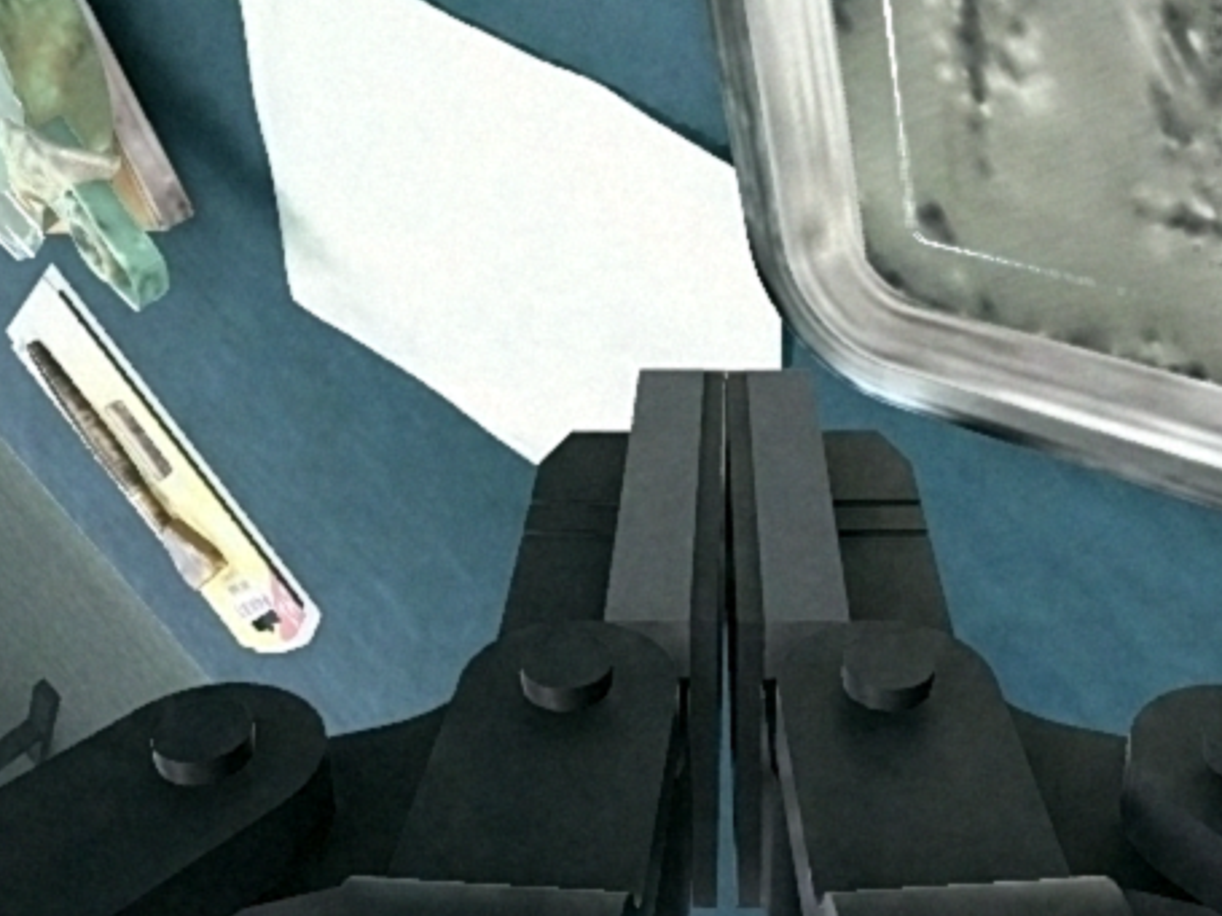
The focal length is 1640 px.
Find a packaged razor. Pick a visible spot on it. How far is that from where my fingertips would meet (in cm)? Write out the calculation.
Where the fingertips would meet: pixel (727, 517), depth ≈ 12.8 cm
Packaged razor: pixel (47, 342), depth ≈ 73.7 cm
Ahead = object depth - fingertip depth = 73.7 - 12.8 = 60.9 cm
Right of the fingertips ≈ -30.5 cm
Down from the fingertips ≈ -1.1 cm
Distance = sqrt(ahead^2 + right^2 + down^2) = sqrt(60.9^2 + (-30.5)^2 + (-1.1)^2) = 68.1 cm
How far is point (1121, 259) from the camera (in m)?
0.325
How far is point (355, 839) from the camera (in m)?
0.085
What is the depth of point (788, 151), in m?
0.355
